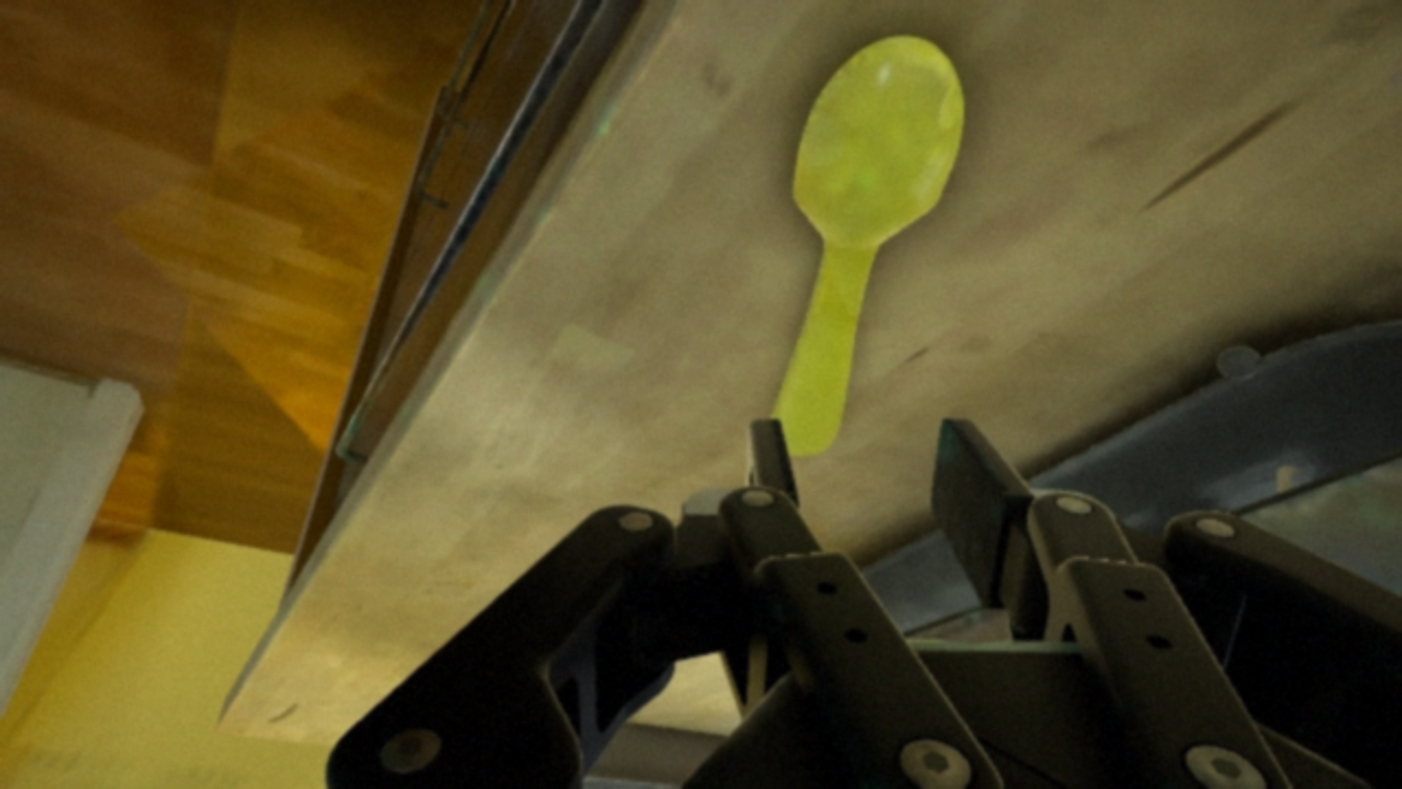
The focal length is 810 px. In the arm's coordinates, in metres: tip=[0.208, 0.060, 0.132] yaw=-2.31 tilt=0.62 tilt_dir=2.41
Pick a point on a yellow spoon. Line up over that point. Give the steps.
Yellow spoon: pixel (910, 117)
Where the gripper would land: (834, 265)
Offset right in the picture ≈ 0.007 m
Offset up in the picture ≈ 0.050 m
Picture right, in the arm's axes = (cos(yaw), sin(yaw)) = (cos(-2.31), sin(-2.31)) = (-0.674, -0.739)
Picture up, in the arm's axes = (-sin(yaw), cos(yaw)) = (0.739, -0.674)
Move = offset right × picture right + offset up × picture up = 0.007 × (-0.674, -0.739) + 0.050 × (0.739, -0.674) = (0.032, -0.039) m
Goal = tip + move = (0.208, 0.060) + (0.032, -0.039) = (0.240, 0.021) m
Distance to move = √(0.032² + (-0.039)²) = 0.050 m
Already lined up (within 0.02 m)? 0.050 ≥ 0.02, so no
